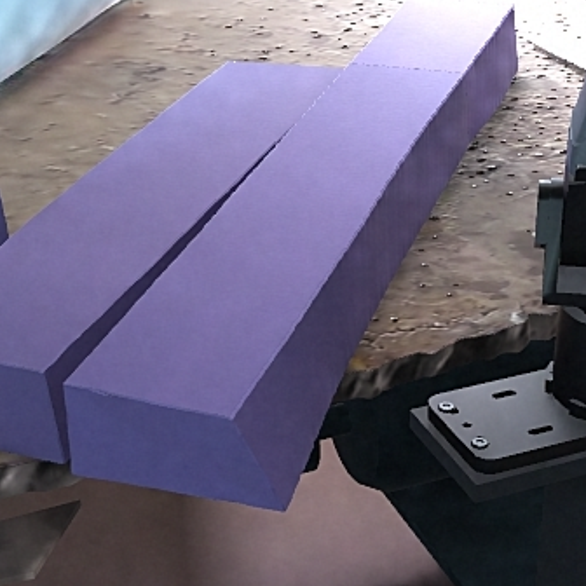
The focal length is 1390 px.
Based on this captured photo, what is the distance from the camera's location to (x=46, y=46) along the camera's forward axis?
4.263ft

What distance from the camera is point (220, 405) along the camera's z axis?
715 millimetres

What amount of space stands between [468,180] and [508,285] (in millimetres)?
178

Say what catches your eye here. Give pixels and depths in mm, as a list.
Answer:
- long purple foam strip [211,351]: 761 mm
- purple foam block [429,23]: 1255 mm

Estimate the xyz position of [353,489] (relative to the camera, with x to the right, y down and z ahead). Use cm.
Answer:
(9.8, 32.1, 226.6)

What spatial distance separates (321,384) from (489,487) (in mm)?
120

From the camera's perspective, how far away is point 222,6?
153.6 centimetres

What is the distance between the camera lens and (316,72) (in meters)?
1.164

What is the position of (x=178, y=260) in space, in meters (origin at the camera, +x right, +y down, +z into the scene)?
(-0.070, -0.020, 0.854)

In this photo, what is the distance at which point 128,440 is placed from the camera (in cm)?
73.7

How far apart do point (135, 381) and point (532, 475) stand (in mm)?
221

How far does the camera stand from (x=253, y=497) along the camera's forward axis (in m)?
0.728

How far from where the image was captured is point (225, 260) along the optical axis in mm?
853

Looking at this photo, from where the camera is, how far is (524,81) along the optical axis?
1.308 meters
